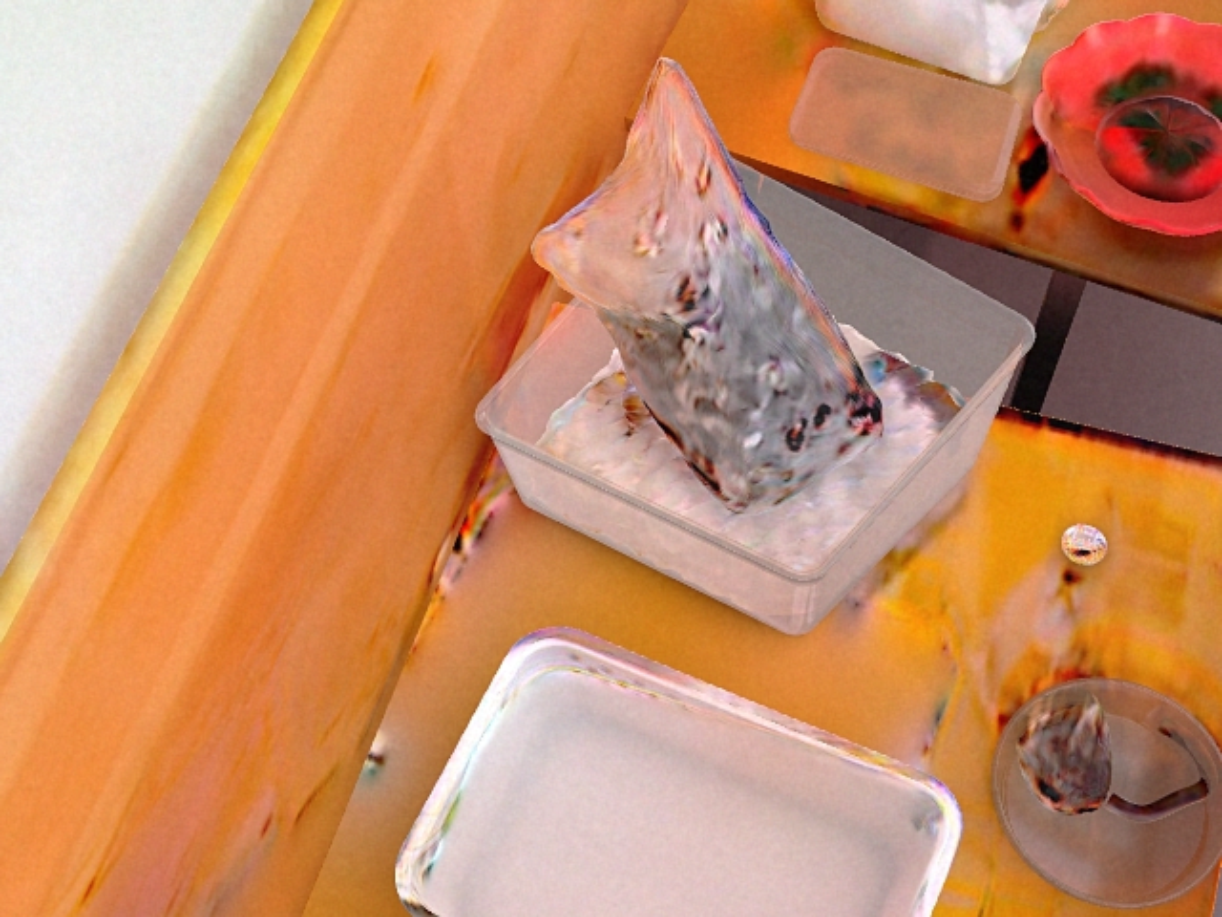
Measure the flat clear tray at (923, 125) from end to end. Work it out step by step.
Actual span ≈ 18.2 cm
Opposite edges: (800, 94), (1011, 152)
Span in pixels = sqrt((1011 - 800)^2 + (152 - 94)^2) = 219 px
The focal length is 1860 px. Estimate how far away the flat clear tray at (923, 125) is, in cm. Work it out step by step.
Depth = focal length * actual span / span in pixels = 1860 * 18.2 / 219 = 154.6 cm
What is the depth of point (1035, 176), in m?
1.534
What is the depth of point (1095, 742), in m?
1.285
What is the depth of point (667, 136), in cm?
131.1
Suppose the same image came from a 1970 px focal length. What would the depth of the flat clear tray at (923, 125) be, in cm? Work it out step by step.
Depth = focal length * actual span / span in pixels = 1970 * 18.2 / 219 = 163.7 cm
